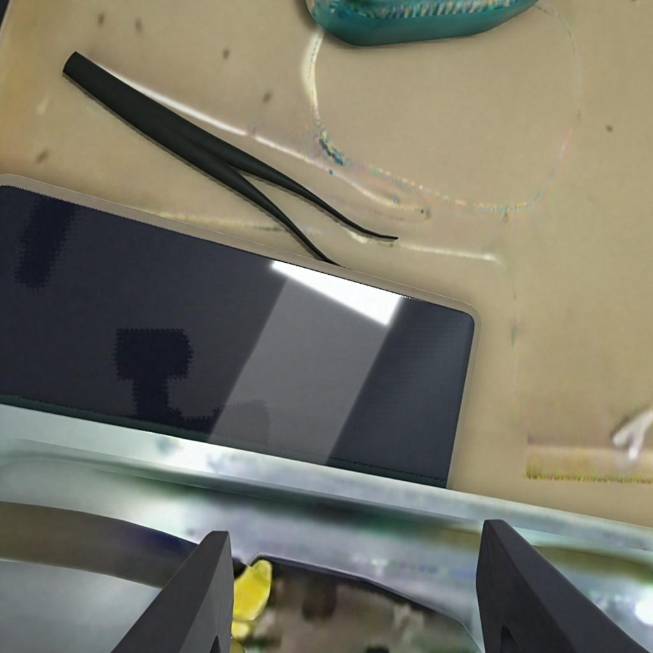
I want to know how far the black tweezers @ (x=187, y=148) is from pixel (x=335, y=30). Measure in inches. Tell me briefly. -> Estimated: 2.5 in.
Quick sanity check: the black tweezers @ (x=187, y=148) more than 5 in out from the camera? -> yes
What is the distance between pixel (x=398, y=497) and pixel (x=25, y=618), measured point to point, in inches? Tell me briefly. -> Close to 4.5 in.
